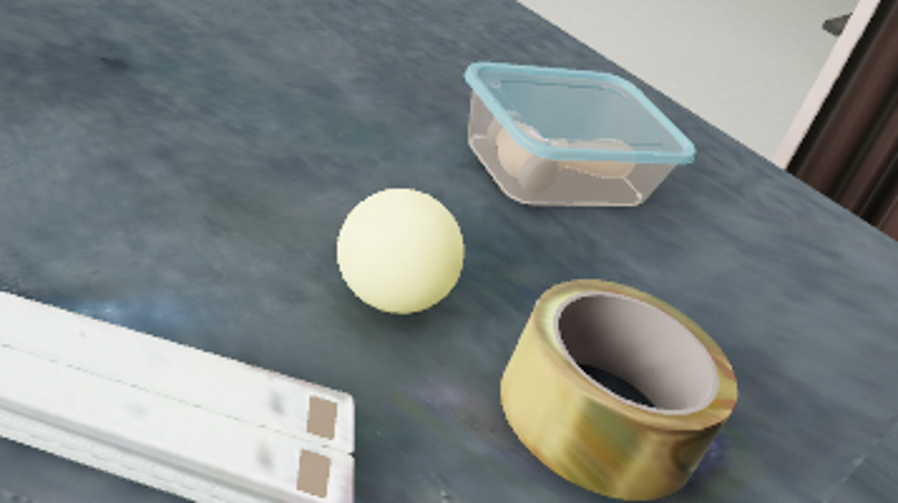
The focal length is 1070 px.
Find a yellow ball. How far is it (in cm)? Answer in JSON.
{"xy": [381, 262], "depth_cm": 58.8}
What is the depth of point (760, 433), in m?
0.646
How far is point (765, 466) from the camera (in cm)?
62.2
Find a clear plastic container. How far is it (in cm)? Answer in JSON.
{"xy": [496, 144], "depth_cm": 78.1}
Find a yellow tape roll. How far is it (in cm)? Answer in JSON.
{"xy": [640, 448], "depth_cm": 54.1}
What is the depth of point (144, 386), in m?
0.495
